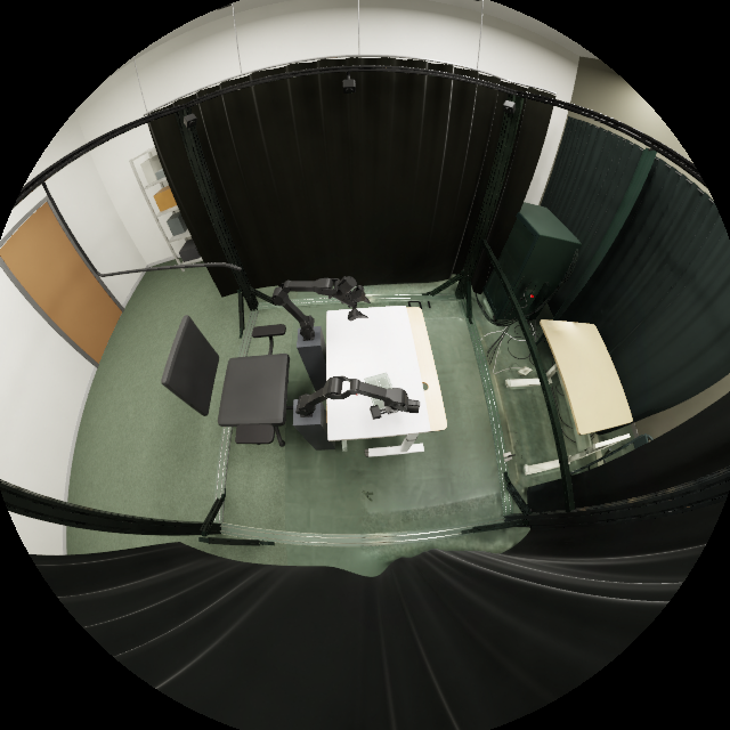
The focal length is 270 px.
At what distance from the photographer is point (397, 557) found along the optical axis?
1.40m

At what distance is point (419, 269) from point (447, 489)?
78.39 inches

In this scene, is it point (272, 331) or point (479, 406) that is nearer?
point (272, 331)

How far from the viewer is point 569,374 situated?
126.4cm

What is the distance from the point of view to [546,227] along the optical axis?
1540mm

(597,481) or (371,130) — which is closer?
(597,481)

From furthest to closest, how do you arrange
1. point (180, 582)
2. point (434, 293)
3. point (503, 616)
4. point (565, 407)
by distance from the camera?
point (434, 293)
point (565, 407)
point (180, 582)
point (503, 616)

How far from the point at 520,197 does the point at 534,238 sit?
36.8cm

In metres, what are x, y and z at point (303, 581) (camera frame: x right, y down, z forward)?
(-0.326, 1.153, 1.064)

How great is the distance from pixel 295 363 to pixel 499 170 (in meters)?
2.19

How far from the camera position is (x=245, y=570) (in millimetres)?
1166

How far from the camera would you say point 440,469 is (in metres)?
1.71

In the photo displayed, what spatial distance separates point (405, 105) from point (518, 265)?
1.49 meters

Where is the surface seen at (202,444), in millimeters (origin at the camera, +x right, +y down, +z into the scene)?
(-1298, 633, 1786)

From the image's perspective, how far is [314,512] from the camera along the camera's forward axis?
5.128 ft

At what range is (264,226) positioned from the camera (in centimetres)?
201.5

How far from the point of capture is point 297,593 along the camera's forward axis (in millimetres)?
896

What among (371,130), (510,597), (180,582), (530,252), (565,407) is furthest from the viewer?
(565,407)

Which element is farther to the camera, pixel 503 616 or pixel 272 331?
pixel 272 331

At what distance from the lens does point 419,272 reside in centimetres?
250.7

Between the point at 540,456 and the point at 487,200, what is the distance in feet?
6.62

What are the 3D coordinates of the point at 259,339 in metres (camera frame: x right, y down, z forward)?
(-0.969, -0.236, 2.303)

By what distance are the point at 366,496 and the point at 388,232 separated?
2.08 m
